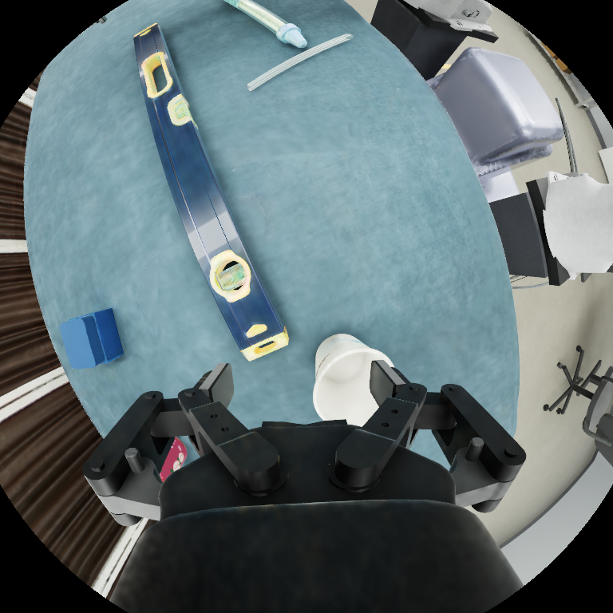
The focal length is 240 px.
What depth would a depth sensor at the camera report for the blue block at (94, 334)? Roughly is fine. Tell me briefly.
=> About 8 in.
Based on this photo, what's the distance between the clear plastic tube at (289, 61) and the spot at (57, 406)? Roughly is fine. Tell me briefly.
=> About 35 in.
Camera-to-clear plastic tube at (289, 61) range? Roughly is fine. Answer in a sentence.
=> That's 8 in.
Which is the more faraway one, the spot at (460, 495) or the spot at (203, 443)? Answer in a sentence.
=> That would be the spot at (203, 443).
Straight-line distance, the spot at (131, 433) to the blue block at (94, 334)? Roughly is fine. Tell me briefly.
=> Just about 9 in.
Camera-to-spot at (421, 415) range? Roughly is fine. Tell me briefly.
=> 4 in.
